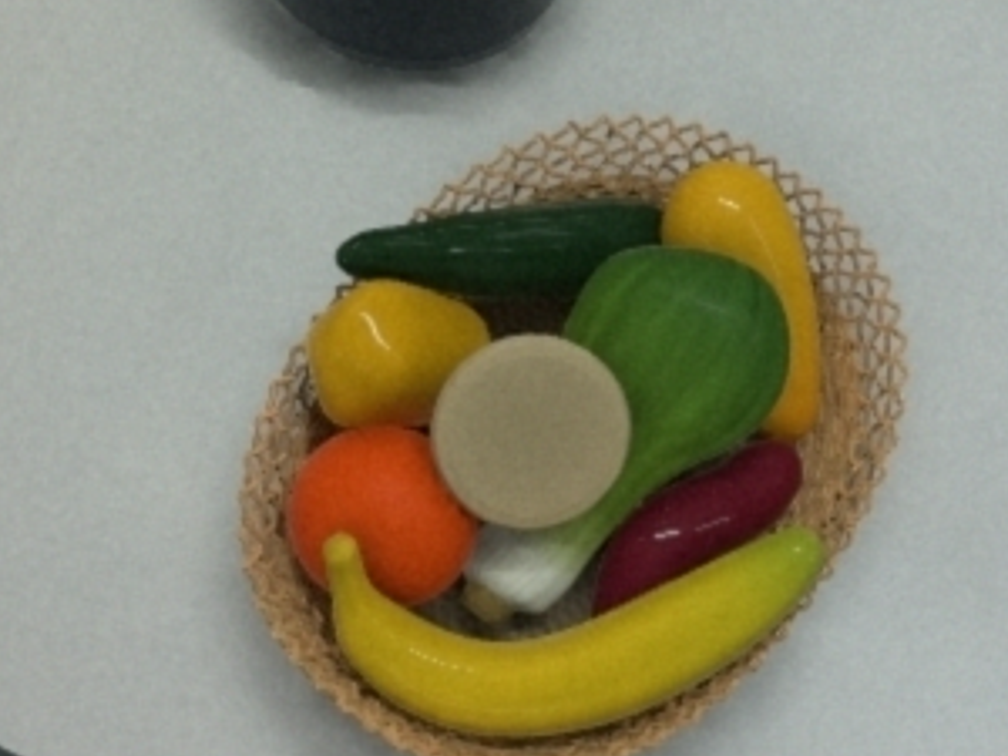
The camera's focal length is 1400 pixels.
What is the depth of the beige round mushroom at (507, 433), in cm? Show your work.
True span ≈ 7.9 cm
Opposite edges: (430, 433), (631, 433)
Span in the image = 631 - 430 = 201 px
Distance from the camera = focal length · true span / span in the image = 1400 · 7.9 / 201 = 55.0 cm
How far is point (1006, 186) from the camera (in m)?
0.731
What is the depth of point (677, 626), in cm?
53.6
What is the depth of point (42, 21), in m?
0.678
